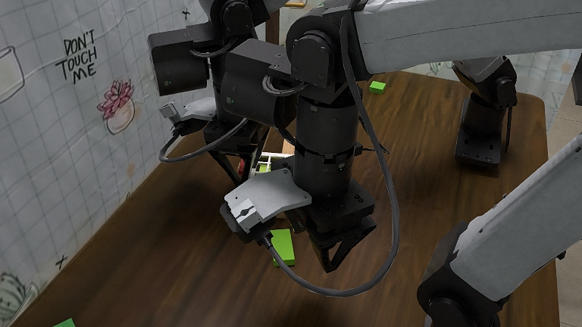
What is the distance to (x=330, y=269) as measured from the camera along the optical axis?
1.805 feet

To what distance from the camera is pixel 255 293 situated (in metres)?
0.632

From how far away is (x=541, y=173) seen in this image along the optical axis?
0.390m

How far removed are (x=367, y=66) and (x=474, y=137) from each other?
54.8 cm

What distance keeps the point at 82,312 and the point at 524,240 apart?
0.488 m

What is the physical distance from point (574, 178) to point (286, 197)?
0.236m

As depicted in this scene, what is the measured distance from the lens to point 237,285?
64.1 cm

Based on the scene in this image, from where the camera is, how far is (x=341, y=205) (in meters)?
0.484

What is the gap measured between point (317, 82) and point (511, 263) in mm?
217

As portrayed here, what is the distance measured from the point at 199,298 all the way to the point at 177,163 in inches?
10.82

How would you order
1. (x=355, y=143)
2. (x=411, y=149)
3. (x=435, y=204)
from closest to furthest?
(x=355, y=143) → (x=435, y=204) → (x=411, y=149)

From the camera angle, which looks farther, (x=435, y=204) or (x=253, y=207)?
(x=435, y=204)

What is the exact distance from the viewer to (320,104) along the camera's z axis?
1.410 feet

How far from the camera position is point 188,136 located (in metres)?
0.893

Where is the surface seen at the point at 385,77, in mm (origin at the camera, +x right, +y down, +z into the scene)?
(200, -182, 1083)

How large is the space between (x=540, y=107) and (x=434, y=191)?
1.226 ft

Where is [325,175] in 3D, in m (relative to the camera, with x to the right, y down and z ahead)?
(0.032, 0.011, 0.470)

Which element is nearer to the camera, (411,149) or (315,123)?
(315,123)

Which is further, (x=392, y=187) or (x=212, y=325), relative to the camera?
(x=212, y=325)

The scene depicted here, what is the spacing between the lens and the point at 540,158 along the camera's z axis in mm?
870

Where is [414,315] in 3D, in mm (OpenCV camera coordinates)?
(148, 182, 613)

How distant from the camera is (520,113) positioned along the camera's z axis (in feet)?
3.229

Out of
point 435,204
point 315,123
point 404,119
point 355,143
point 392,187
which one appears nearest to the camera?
point 392,187
